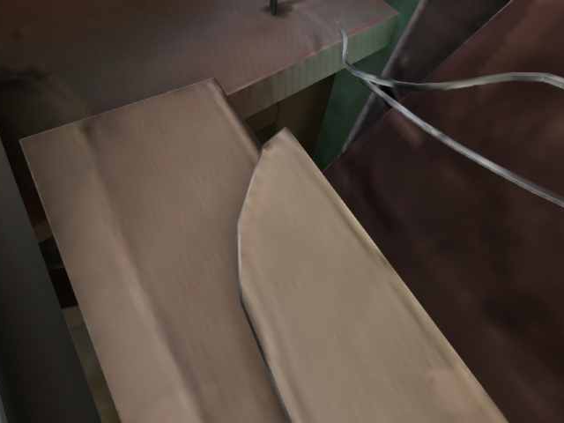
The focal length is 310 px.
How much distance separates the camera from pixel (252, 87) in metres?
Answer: 0.130 m
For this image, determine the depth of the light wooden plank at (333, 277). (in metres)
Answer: 0.075 m
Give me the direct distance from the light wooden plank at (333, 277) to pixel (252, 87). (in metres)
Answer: 0.091 m
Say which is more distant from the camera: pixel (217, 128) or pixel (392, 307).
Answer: pixel (217, 128)
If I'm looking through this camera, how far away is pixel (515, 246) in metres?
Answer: 0.103 m
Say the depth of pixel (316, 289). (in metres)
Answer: 0.074 m
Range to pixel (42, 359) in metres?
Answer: 0.068 m
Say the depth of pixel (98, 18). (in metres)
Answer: 0.139 m
